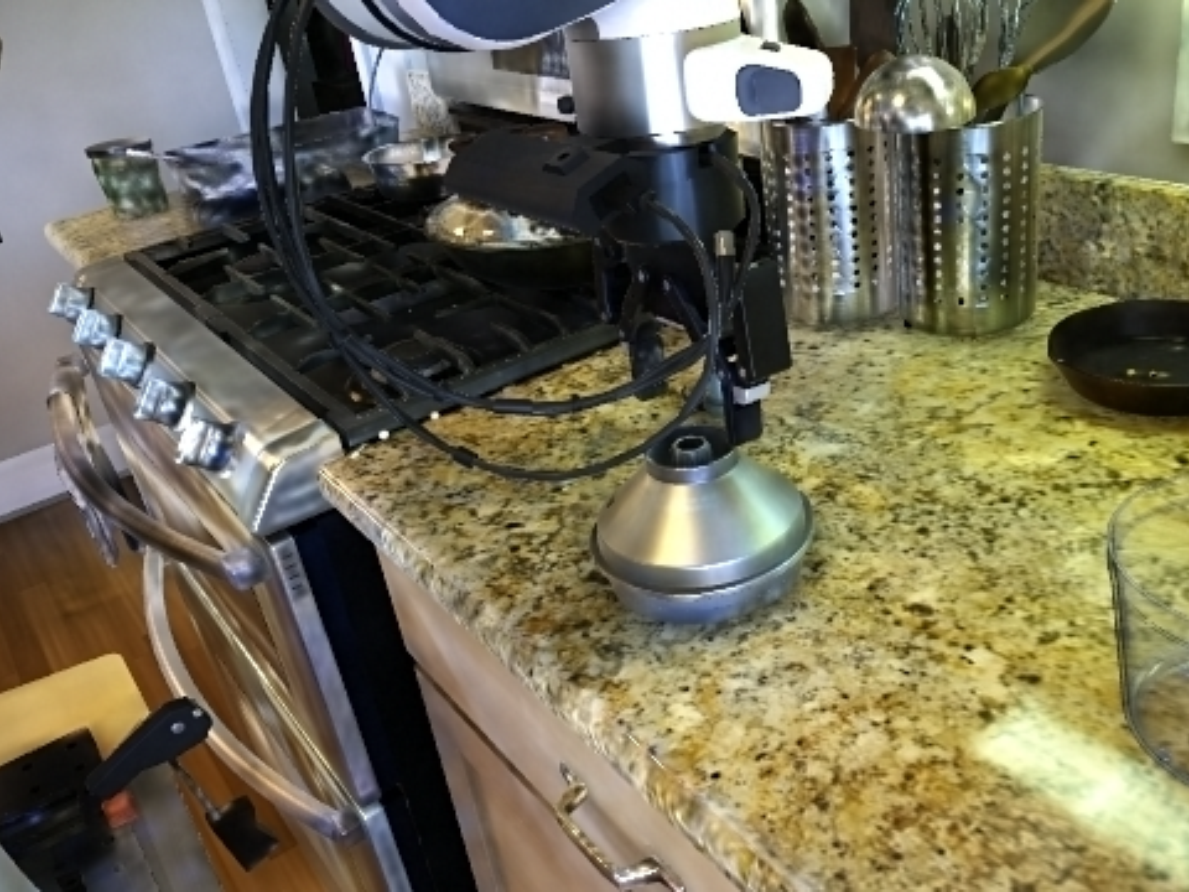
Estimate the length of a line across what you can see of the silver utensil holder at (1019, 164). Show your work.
Actual size ≈ 11.7 cm
Edges: (894, 215), (1039, 215)
Size in the image = 1039 - 894 = 145 px
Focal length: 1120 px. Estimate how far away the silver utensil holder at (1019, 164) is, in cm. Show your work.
Distance from the camera = focal length × actual size / size in the image = 1120 × 11.7 / 145 = 90.4 cm
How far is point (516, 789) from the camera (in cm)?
82.8
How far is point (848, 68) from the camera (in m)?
0.925
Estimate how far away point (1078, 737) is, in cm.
53.5
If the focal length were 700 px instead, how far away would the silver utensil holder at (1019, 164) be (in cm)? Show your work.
Distance from the camera = focal length × actual size / size in the image = 700 × 11.7 / 145 = 56.5 cm
